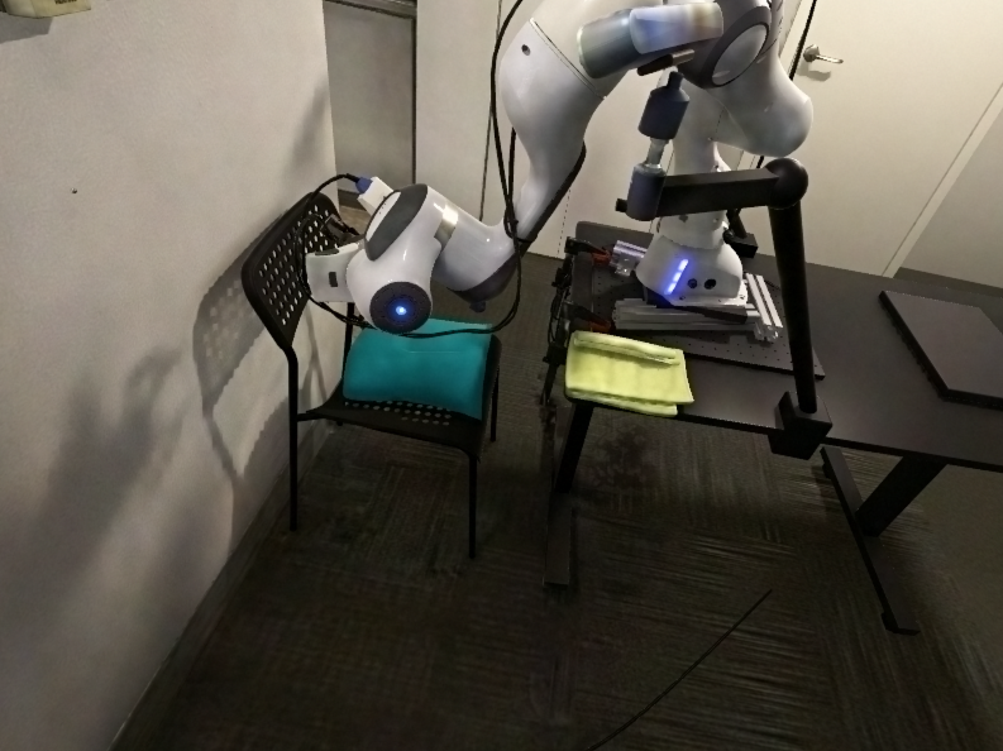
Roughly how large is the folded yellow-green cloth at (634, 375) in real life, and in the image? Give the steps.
True size ≈ 21.3 cm
Edges: (566, 361), (689, 387)
Size in the image = √((689 − 566)² + (387 − 361)²) = 126 px
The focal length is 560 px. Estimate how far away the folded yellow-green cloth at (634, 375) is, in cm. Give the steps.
Depth = focal length × true size ÷ size in the image = 560 × 21.3 ÷ 126 = 94.7 cm
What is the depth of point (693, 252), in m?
1.02
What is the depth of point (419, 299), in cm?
64.5
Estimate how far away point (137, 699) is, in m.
1.01
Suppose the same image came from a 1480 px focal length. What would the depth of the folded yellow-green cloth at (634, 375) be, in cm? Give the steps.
Depth = focal length × true size ÷ size in the image = 1480 × 21.3 ÷ 126 = 250.2 cm
